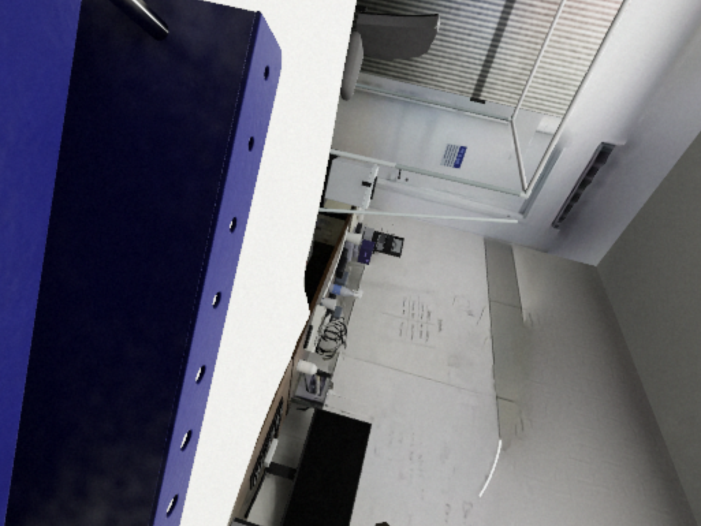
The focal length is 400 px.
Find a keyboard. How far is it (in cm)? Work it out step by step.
Position in the image: (253, 476)
Opposite edges: (250, 487), (282, 400)
Apparent size = √((282 - 250)² + (487 - 400)²) = 93 px
Actual size ≈ 43.7 cm
Depth = focal length · actual size / apparent size = 400 · 43.7 / 93 = 188.0 cm
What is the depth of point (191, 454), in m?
0.125
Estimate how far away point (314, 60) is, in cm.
43.7
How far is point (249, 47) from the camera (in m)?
0.090
